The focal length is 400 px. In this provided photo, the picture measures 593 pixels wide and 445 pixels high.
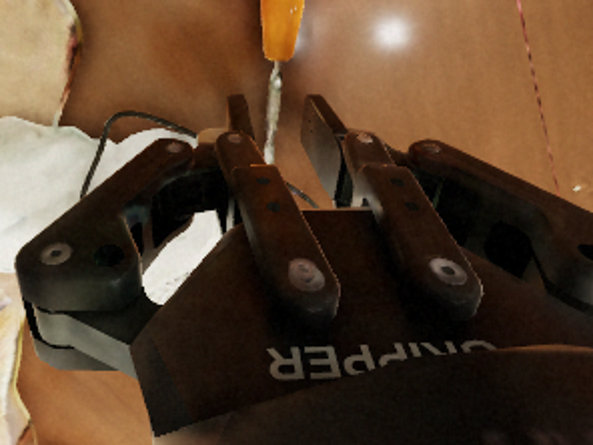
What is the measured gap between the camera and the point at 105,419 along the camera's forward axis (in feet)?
0.980

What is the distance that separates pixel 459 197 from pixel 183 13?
0.115m

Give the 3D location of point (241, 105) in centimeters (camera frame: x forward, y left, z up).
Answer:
(14.5, 2.2, 4.5)

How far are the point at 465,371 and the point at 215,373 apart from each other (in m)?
0.036

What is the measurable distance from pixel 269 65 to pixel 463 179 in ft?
0.279

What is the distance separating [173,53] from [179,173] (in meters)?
0.070

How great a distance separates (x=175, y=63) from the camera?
0.493 ft

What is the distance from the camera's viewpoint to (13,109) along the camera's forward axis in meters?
0.143

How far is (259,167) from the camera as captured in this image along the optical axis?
101 mm

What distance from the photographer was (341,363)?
73 mm

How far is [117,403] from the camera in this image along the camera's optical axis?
290mm

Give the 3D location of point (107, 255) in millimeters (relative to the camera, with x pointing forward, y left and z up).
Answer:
(79, 39, -6)

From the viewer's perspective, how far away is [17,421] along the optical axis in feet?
0.851

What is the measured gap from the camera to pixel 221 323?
0.243 ft

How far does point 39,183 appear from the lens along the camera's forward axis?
152 millimetres

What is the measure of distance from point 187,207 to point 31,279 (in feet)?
0.175

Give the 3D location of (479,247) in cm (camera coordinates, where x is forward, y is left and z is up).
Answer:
(12.7, -4.6, -0.3)
